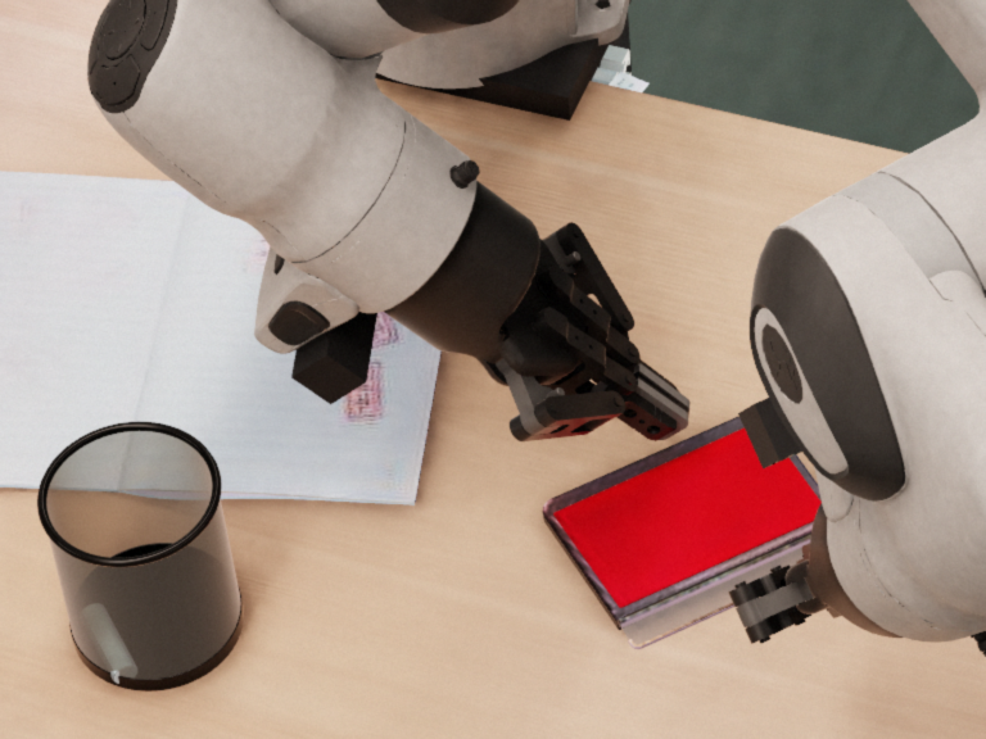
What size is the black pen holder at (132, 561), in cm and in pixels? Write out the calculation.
Actual size ≈ 13.0 cm
Edges: (110, 424), (181, 686)
Apparent size = √((181 − 110)² + (686 − 424)²) = 271 px
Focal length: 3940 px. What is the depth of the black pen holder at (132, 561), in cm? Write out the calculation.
Distance = focal length × actual size ÷ apparent size = 3940 × 13.0 ÷ 271 = 189.0 cm
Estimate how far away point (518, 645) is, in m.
1.877
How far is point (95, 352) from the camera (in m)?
2.016
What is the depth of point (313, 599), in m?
1.904
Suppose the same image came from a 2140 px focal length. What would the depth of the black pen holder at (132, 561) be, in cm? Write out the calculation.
Distance = focal length × actual size ÷ apparent size = 2140 × 13.0 ÷ 271 = 102.7 cm
